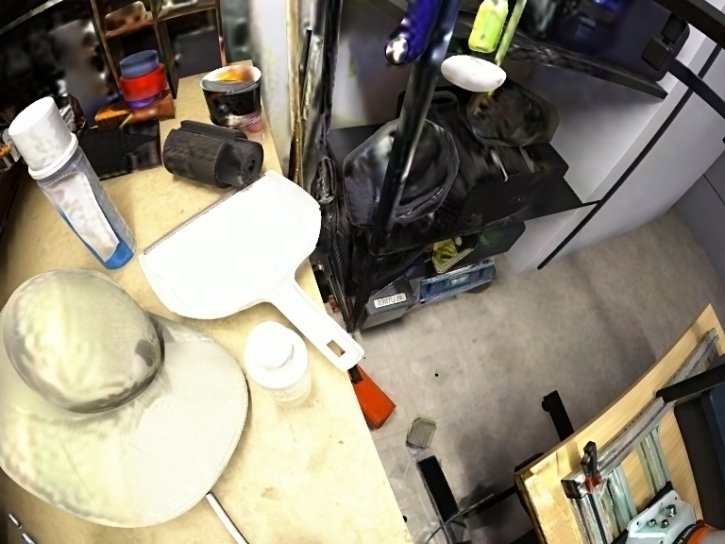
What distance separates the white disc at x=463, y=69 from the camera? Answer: 35 centimetres or so.
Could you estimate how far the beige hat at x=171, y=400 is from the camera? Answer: Around 29 centimetres.
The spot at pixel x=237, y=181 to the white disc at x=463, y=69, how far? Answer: Around 34 centimetres, point to point.
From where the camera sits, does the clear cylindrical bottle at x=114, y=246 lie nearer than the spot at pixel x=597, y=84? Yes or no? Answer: Yes.
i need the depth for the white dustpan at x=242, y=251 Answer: Its depth is about 45 centimetres.
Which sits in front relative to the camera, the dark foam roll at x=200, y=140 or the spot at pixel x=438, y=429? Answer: The dark foam roll at x=200, y=140 sits closer.
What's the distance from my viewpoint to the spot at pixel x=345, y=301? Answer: The camera is 139 centimetres from the spot at pixel x=345, y=301.
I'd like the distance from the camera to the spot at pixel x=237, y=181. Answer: Depth: 45 centimetres.
